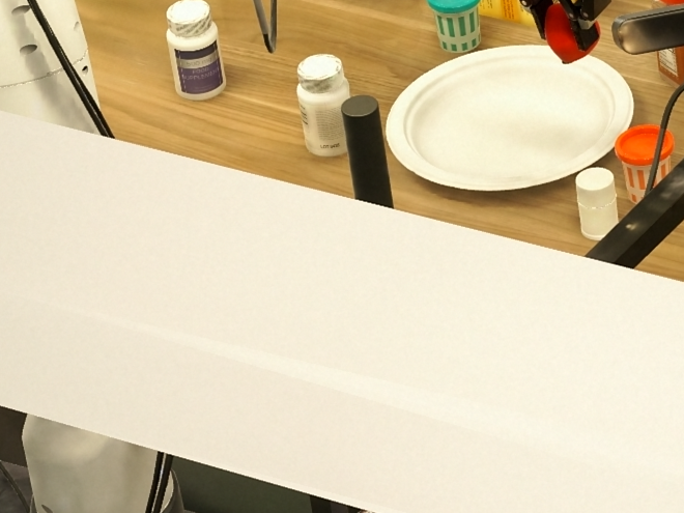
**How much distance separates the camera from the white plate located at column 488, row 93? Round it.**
4.6 m

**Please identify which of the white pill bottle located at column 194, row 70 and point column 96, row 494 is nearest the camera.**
Point column 96, row 494

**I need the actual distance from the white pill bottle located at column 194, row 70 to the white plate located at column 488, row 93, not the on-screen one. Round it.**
0.3 m

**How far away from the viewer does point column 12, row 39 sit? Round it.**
3.9 m

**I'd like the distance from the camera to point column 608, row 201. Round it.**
4.4 m

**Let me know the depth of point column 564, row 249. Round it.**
4.4 m

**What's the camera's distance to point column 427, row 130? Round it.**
4.6 m

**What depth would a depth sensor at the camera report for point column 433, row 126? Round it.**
4.6 m

